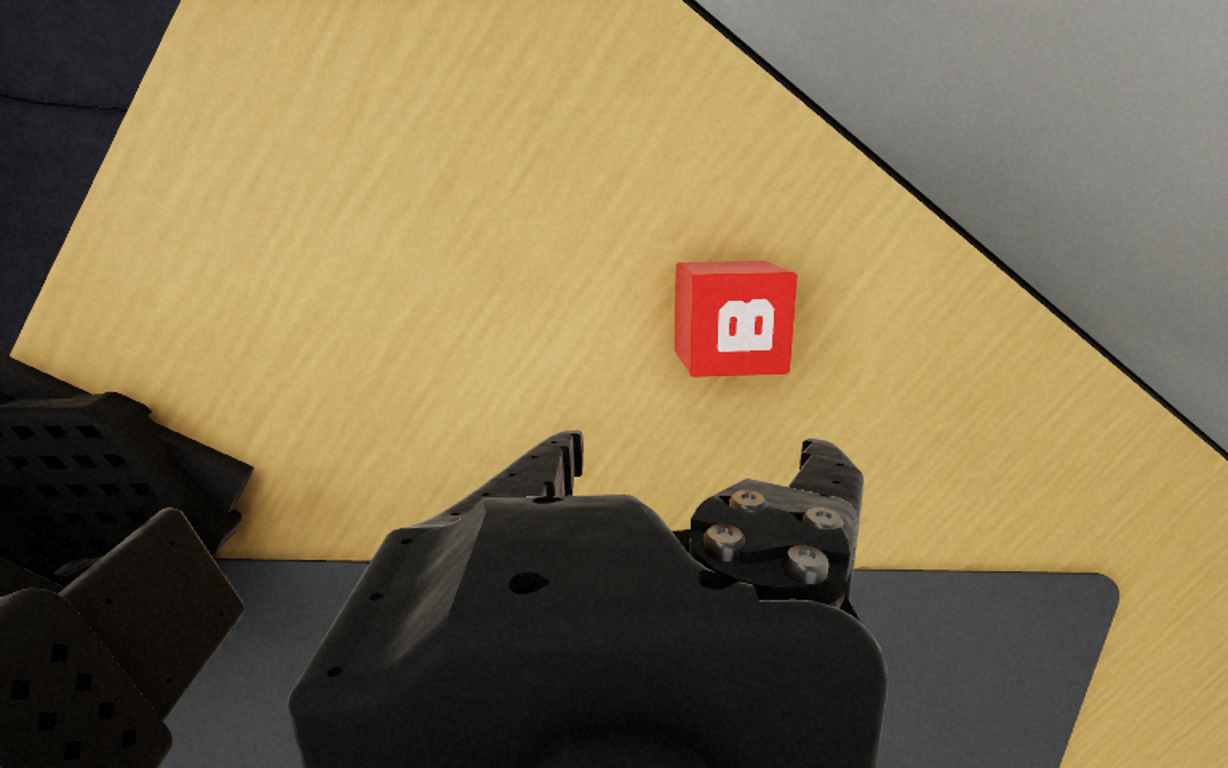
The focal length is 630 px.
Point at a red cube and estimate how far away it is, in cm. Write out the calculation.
Location: (709, 324)
Edge pixels: (674, 319), (794, 319)
Apparent size = 794 - 674 = 120 px
True size ≈ 3.7 cm
Depth = focal length · true size / apparent size = 630 · 3.7 / 120 = 19.4 cm
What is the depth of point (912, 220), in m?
0.20
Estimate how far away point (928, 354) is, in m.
0.22
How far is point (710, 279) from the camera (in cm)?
17.3
